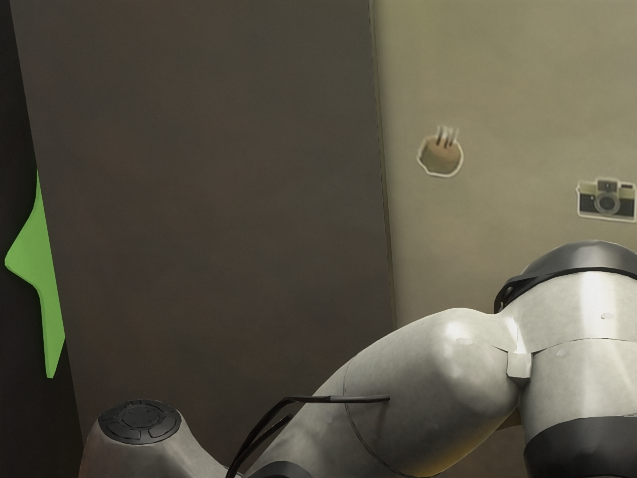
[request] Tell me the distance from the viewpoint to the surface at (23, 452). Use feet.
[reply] 6.8 ft or so.
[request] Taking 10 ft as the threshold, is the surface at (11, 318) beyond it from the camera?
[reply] No.
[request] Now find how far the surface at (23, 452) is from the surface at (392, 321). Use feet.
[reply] Approximately 1.7 ft.
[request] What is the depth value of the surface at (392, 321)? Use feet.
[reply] I'd estimate 5.7 ft.
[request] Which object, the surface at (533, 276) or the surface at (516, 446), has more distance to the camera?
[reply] It's the surface at (516, 446).
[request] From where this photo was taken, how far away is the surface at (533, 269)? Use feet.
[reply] It's about 4.9 ft away.
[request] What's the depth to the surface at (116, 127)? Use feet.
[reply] About 5.6 ft.
